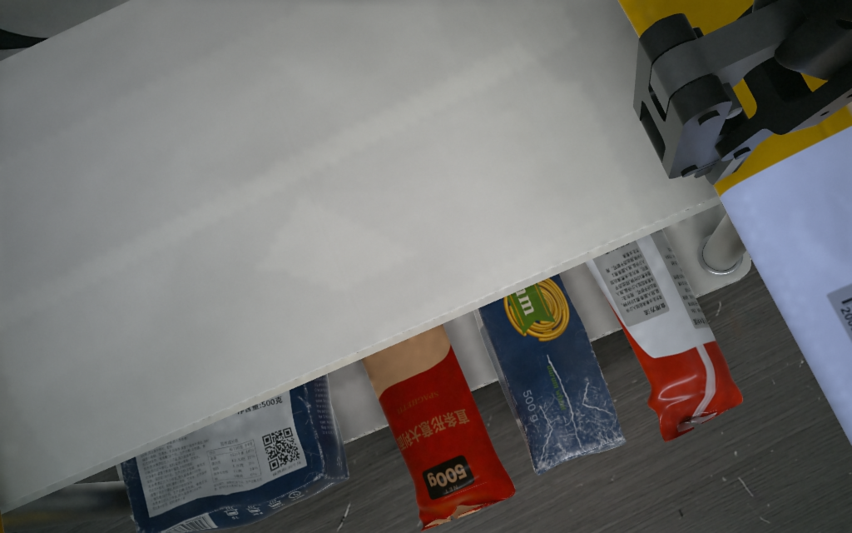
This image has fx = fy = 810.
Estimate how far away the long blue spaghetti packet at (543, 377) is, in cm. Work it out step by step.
Real size ≈ 7.0 cm
Edge pixels: (504, 393), (595, 357)
Apparent size = sqrt((595 - 504)^2 + (393 - 357)^2) = 98 px
Distance = focal length * real size / apparent size = 810 * 7.0 / 98 = 57.9 cm
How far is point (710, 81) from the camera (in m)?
0.185
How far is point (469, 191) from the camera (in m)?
0.331
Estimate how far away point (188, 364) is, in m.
0.334
